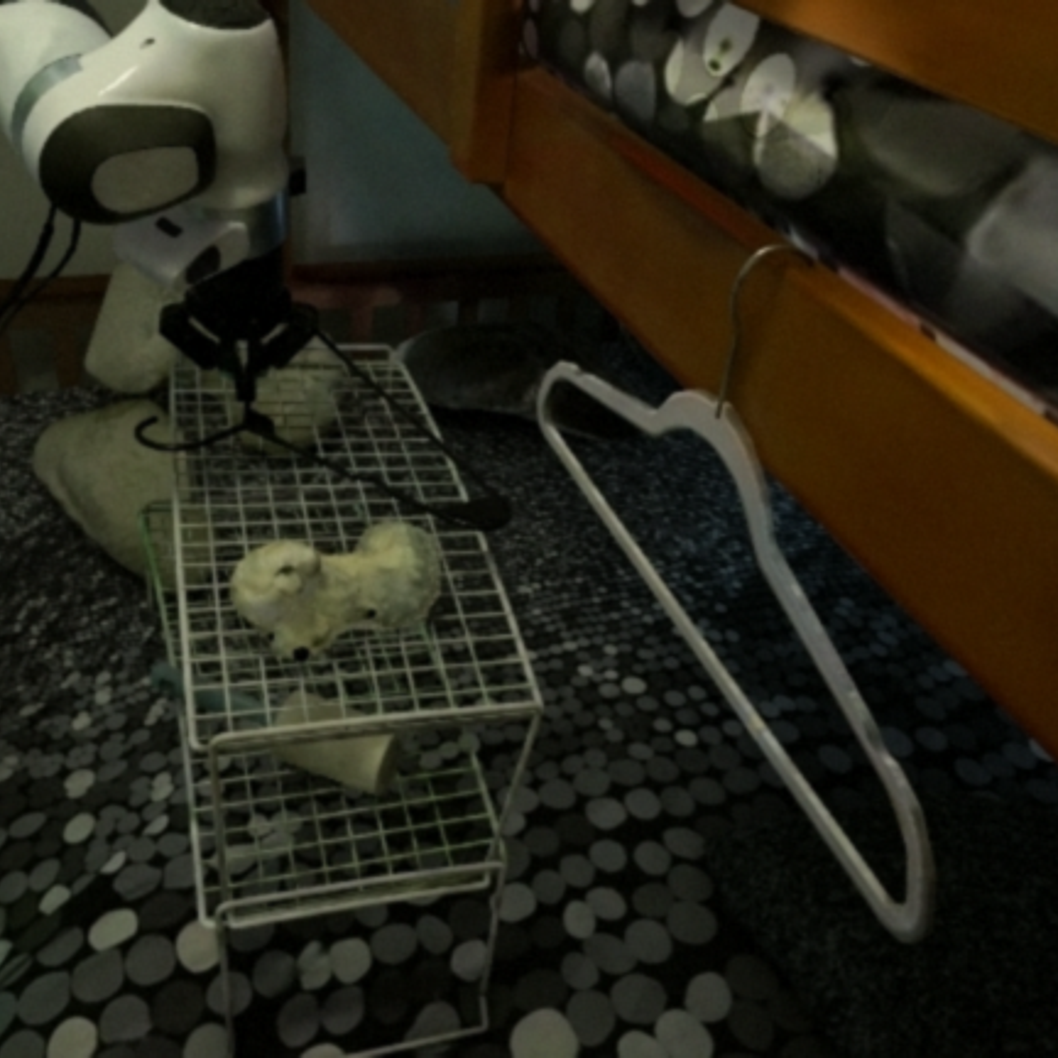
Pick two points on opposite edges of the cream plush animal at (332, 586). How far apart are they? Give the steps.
Actual size ≈ 15.5 cm
Edge pixels: (243, 616), (438, 551)
Apparent size = √((438 − 243)² + (616 − 551)²) = 206 px
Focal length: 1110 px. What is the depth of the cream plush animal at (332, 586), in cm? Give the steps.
Distance from the camera = focal length × actual size / apparent size = 1110 × 15.5 / 206 = 83.5 cm
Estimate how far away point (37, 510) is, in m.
1.513
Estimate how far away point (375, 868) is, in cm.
108.8
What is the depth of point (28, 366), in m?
1.953
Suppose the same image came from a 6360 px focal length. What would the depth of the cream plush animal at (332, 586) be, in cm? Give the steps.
Distance from the camera = focal length × actual size / apparent size = 6360 × 15.5 / 206 = 478.5 cm
